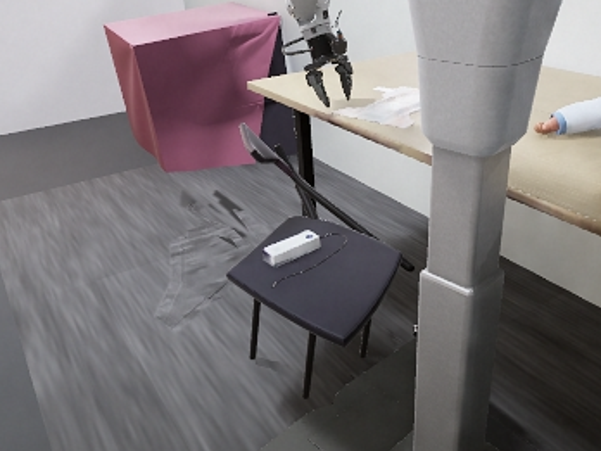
Determine whether the white diaper at 387,111 is positioned at a distance of less than 2 m from the camera.

Yes

Determine whether pixel 107,235 is positioned at a distance of less than 1.5 m from the camera.

No

Determine whether the white power bank at 291,244 is positioned at a distance of less than 0.8 m from the camera.

No

Determine whether pixel 575,323 is positioned at a distance of less than 4 m from the camera.

Yes

Determine whether pixel 432,362 is positioned at a distance of less than 2 m from the camera.

Yes

Determine whether pixel 216,241 is positioned at a distance of less than 1.8 m from the camera.

No

